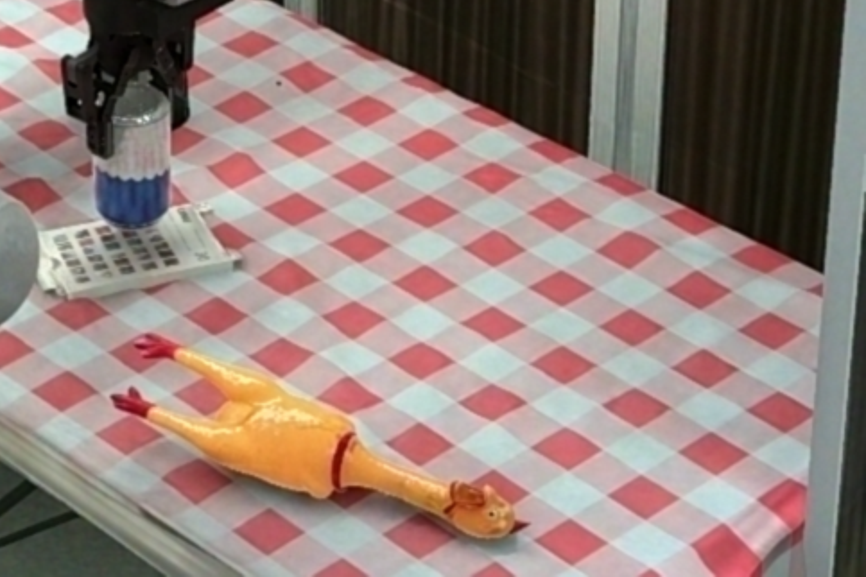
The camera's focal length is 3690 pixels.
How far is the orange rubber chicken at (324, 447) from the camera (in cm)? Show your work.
Physical span ≈ 6.5 cm
Endpoints: (303, 490), (341, 414)
Apparent span = √((341 − 303)² + (490 − 414)²) = 85 px
Depth = focal length × physical span / apparent span = 3690 × 6.5 / 85 = 282.2 cm
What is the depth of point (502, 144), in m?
3.290
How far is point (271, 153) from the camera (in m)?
3.280
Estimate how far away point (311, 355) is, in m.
2.998
